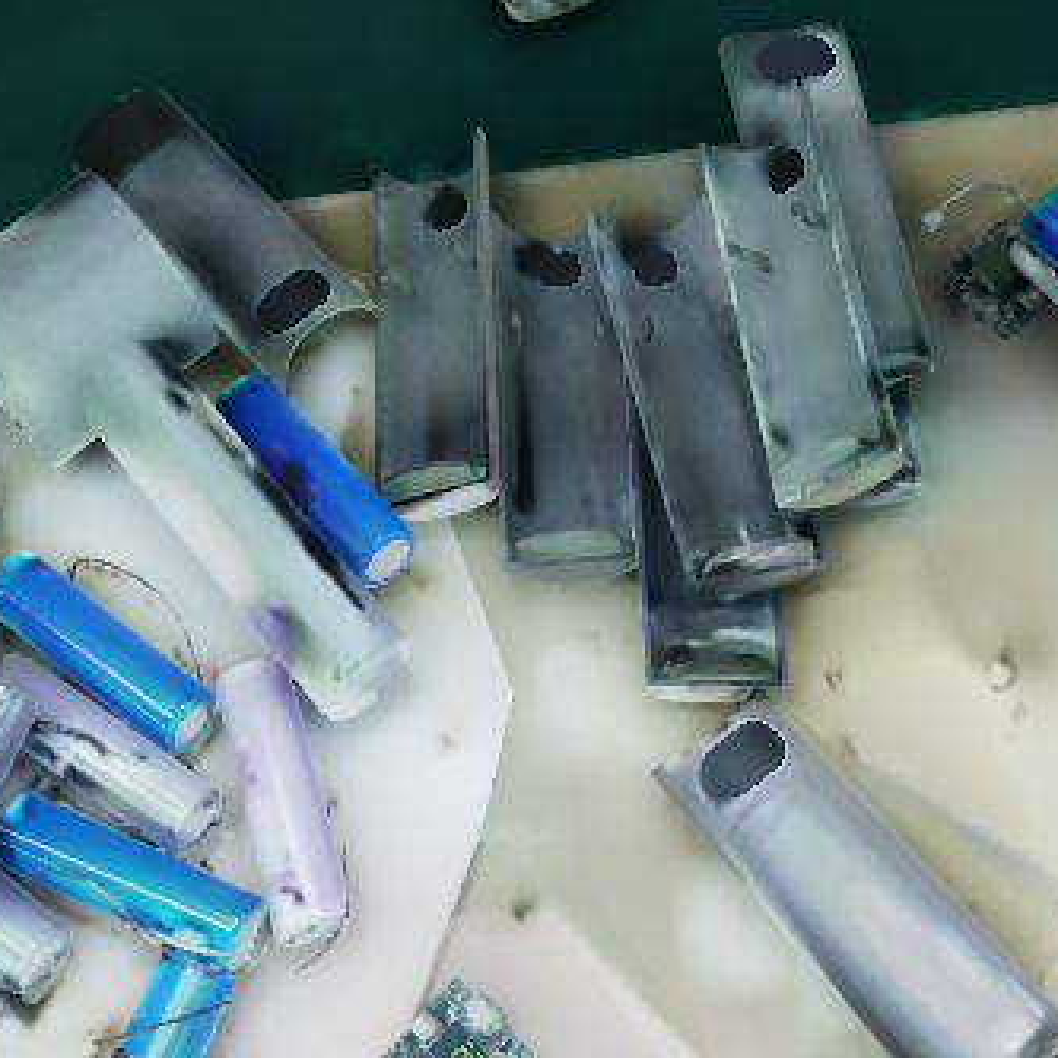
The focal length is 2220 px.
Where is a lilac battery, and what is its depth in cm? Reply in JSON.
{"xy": [274, 830], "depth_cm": 49.9}
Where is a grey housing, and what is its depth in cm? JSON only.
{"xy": [551, 478], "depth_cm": 55.1}
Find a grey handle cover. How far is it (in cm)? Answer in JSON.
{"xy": [754, 805], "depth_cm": 48.9}
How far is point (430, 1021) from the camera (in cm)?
48.7
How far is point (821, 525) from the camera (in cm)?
53.8
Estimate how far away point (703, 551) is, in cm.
51.8
